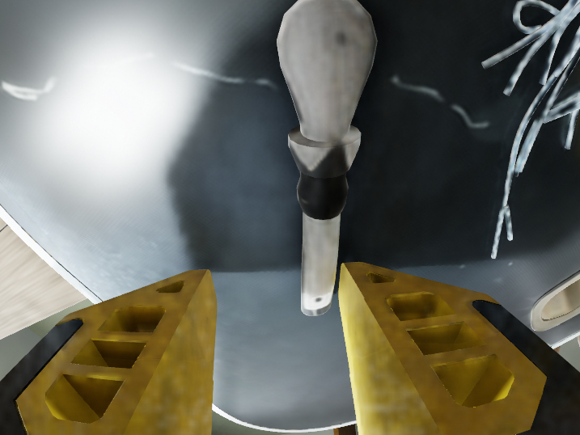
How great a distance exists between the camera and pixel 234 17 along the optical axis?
6.3 cm

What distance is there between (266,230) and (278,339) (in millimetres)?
50

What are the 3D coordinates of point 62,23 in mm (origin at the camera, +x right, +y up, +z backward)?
(-46, 39, -60)

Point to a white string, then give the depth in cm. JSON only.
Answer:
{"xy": [522, 161], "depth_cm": 8.0}

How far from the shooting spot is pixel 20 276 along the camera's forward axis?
620mm

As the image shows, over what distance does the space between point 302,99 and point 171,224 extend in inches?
1.94

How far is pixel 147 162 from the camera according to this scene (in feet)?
0.27

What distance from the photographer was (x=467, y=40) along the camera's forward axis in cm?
6.5

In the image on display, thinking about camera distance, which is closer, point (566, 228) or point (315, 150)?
point (315, 150)

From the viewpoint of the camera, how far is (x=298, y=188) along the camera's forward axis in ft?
0.26

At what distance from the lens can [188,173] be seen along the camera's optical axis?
0.277 ft

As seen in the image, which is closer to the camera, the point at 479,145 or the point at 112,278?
the point at 479,145

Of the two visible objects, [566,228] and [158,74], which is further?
[566,228]

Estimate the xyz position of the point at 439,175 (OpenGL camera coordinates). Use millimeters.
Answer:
(35, 10, -86)

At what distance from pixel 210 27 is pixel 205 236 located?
5.2 centimetres

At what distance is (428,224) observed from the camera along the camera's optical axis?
9.5 centimetres

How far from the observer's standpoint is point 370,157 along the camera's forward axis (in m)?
0.08
